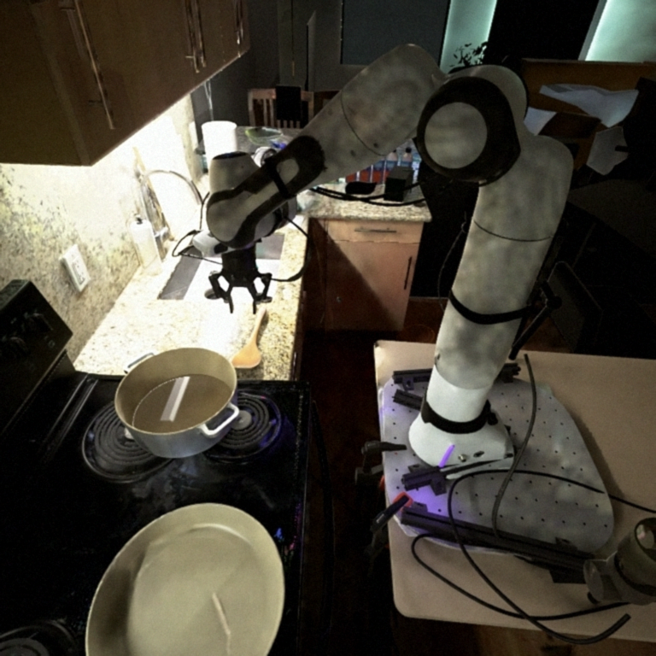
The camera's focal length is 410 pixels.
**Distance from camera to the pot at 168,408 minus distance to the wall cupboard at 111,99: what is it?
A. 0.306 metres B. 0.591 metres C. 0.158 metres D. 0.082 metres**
C. 0.158 metres

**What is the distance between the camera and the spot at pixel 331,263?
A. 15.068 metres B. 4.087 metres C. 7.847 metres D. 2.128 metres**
D. 2.128 metres

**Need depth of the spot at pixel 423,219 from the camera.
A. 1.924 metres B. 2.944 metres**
A. 1.924 metres

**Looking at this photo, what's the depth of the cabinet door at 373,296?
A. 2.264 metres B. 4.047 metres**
A. 2.264 metres

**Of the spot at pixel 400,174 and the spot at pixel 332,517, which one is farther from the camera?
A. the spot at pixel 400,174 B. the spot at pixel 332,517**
A. the spot at pixel 400,174

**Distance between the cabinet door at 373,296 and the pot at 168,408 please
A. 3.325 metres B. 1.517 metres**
B. 1.517 metres

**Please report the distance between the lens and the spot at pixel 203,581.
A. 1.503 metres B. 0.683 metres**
B. 0.683 metres

